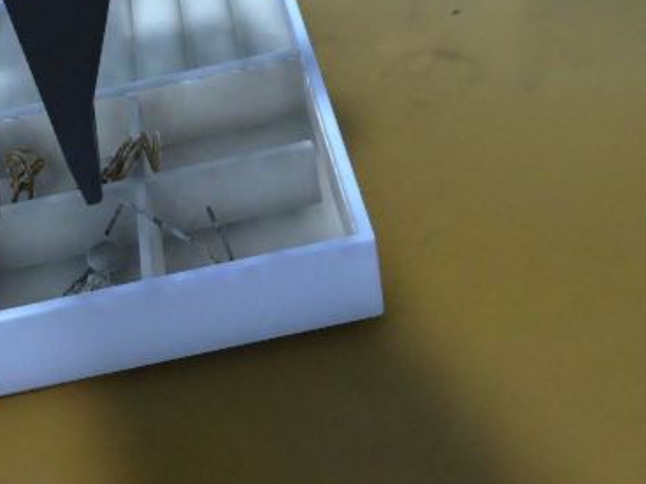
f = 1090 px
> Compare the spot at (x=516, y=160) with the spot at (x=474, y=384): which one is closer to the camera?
spot at (x=474, y=384)
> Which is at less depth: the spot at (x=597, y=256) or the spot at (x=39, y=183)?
spot at (x=597, y=256)
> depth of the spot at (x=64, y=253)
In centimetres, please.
28.2
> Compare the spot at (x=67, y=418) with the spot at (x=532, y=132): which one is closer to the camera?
spot at (x=67, y=418)
